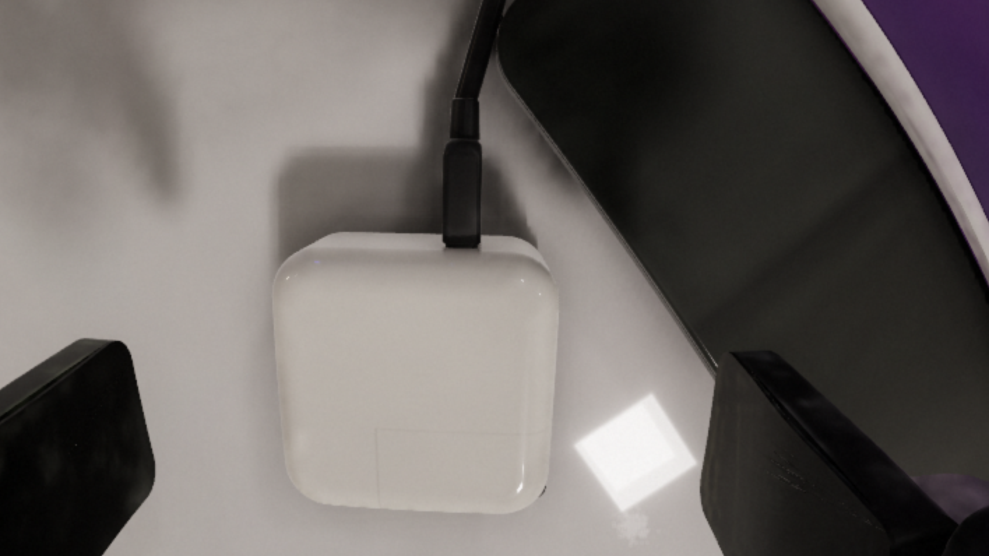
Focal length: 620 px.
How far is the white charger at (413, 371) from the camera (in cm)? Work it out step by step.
Actual span ≈ 4.3 cm
Opposite edges: (276, 368), (554, 376)
Span in pixels = √((554 - 276)² + (376 - 368)²) = 278 px
Distance from the camera = focal length · actual span / span in pixels = 620 · 4.3 / 278 = 9.6 cm
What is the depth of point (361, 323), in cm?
9.0
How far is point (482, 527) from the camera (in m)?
0.13
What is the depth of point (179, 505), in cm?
12.7
